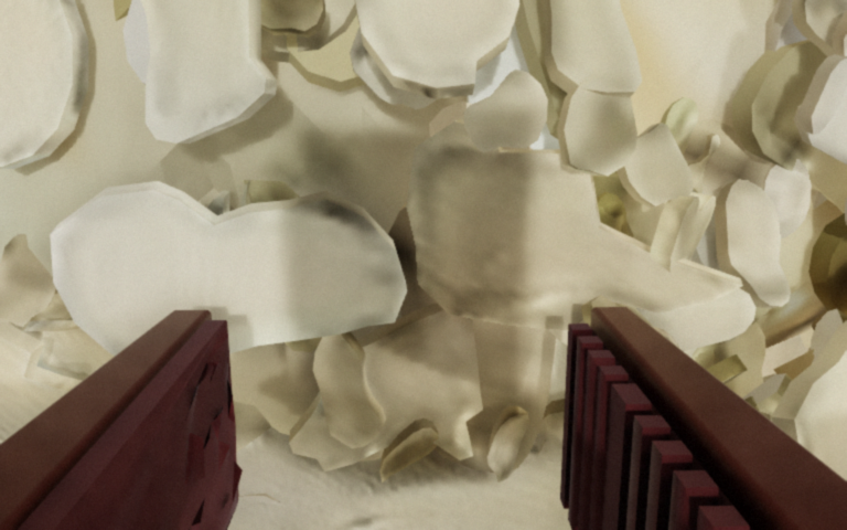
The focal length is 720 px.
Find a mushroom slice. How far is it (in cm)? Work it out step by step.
Position in the image: (381, 373)
Edge pixels: (318, 392), (479, 379)
Apparent size = sqrt((479 - 318)**2 + (392 - 379)**2) = 162 px
True size ~ 2.2 cm
Depth = focal length * true size / apparent size = 720 * 2.2 / 162 = 9.8 cm
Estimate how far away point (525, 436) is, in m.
0.099
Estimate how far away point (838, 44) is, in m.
0.081
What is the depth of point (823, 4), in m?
0.082
